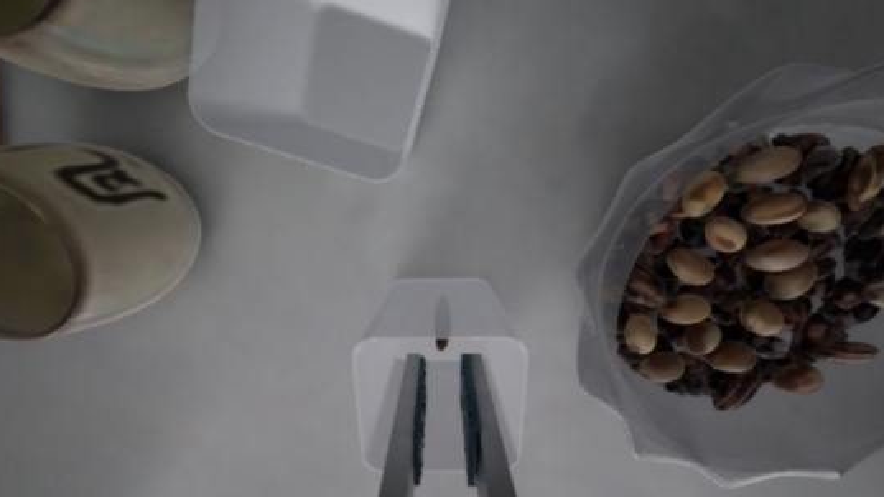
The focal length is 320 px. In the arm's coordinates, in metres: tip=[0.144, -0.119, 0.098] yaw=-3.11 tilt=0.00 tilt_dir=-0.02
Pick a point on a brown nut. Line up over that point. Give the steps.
Brown nut: pixel (860, 180)
Going straight down, the gripper lands at: (443, 348)
Error right in the picture ≈ 0.164 m
Error up in the picture ≈ 0.088 m
Picture right, in the arm's axes = (cos(yaw), sin(yaw)) = (cos(-3.11), sin(-3.11)) = (-1.000, -0.032)
Picture up, in the arm's axes = (-sin(yaw), cos(yaw)) = (0.032, -1.000)
Move = error right * picture right + error up * picture up = 0.164 * (-1.000, -0.032) + 0.088 * (0.032, -1.000) = (-0.161, -0.093) m
New position = tip + move = (0.144, -0.119) + (-0.161, -0.093) = (-0.017, -0.212) m
Length of the move = sqrt((-0.161)^2 + (-0.093)^2) = 0.186 m
Lined up before the move (within 0.02 m)? 0.186 >= 0.02, so no
